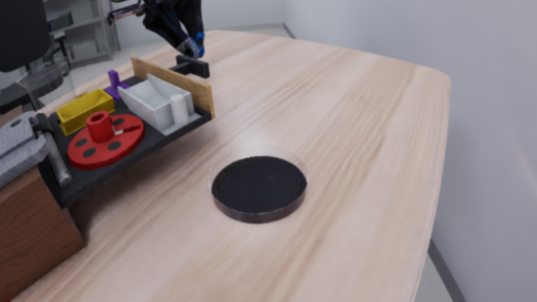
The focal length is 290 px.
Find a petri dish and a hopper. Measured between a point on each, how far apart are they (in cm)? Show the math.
Petri dish: pixel (255, 194), depth ≈ 24.5 cm
Hopper: pixel (74, 121), depth ≈ 24.0 cm
Difference in the image plane ≈ 19.7 cm
Depth difference = 24.5 - 24.0 = 0.5 cm
Straight-line distance = √(difference in the image plane² + depth difference²) = √(19.7² + 0.5²) = 19.7 cm
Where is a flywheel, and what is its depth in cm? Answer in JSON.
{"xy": [102, 142], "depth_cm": 21.7}
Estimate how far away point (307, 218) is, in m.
0.226
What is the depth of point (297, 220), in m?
0.224
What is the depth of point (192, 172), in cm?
27.0
